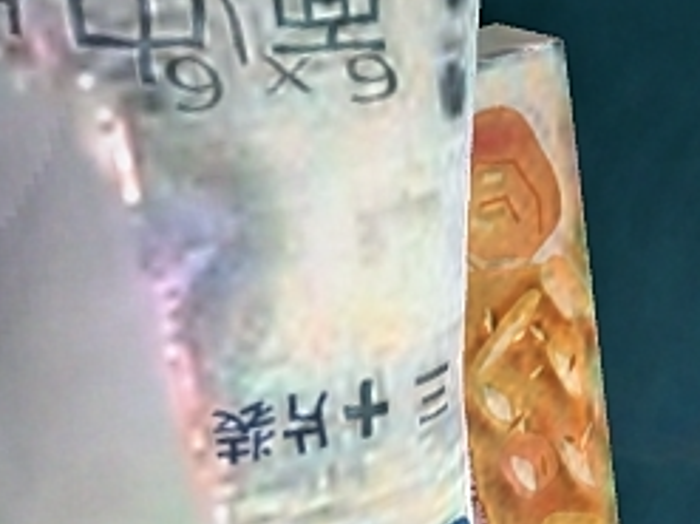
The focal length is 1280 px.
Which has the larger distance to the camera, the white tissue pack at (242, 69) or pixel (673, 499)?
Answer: pixel (673, 499)
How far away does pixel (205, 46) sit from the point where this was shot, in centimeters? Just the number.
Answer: 18.2
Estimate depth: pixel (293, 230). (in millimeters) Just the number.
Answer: 192
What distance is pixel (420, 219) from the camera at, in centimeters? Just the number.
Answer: 20.3
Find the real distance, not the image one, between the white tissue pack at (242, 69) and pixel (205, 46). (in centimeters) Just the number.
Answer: 0.6
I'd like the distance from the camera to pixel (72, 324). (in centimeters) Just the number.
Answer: 18.5
